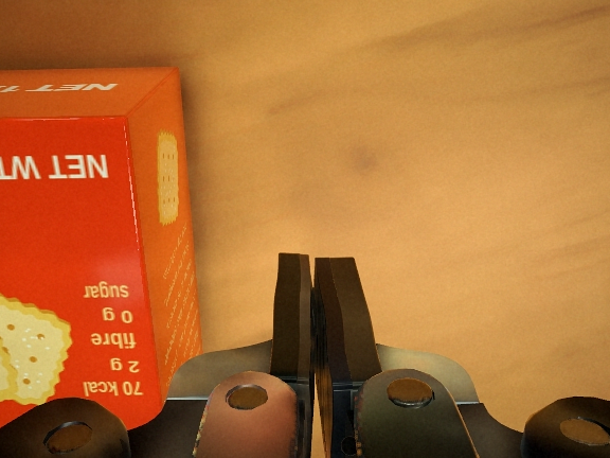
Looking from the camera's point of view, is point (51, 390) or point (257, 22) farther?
point (257, 22)

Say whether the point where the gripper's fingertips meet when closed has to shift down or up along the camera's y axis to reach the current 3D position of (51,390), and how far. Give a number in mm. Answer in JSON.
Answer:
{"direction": "down", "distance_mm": 22}

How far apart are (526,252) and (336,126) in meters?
0.071

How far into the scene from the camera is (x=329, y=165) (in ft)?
0.625

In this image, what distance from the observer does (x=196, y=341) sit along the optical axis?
20.1 cm

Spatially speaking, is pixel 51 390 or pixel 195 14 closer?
pixel 51 390

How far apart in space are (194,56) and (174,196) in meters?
0.040

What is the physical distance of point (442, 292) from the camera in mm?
207

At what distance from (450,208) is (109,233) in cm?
10.5

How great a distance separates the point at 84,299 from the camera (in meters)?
0.138

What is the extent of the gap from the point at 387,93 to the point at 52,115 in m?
0.093

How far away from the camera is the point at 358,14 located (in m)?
0.174

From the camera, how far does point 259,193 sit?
19.4 cm

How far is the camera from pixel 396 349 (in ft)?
0.307

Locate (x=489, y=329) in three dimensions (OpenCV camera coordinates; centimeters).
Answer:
(6.0, 3.2, 21.3)

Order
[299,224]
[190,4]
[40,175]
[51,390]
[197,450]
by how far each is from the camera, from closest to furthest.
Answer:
[197,450] < [40,175] < [51,390] < [190,4] < [299,224]

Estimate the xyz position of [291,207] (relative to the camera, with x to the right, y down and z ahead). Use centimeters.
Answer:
(-0.4, -0.6, 19.6)

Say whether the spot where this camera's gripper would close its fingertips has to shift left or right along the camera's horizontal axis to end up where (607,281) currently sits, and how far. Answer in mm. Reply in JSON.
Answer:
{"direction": "right", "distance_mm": 93}

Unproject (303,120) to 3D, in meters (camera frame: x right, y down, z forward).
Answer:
(0.000, -0.031, 0.185)

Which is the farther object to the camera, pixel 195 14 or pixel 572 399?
pixel 195 14

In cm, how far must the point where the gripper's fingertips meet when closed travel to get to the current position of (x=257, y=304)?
9.1

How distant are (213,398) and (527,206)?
147 millimetres

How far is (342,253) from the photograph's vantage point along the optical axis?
0.202 m

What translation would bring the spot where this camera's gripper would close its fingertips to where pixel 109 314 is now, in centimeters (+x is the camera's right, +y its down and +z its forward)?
(-4.3, 0.4, 2.0)

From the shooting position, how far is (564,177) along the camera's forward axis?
193mm

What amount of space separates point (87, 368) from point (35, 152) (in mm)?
51

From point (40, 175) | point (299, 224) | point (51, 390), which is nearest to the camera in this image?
point (40, 175)
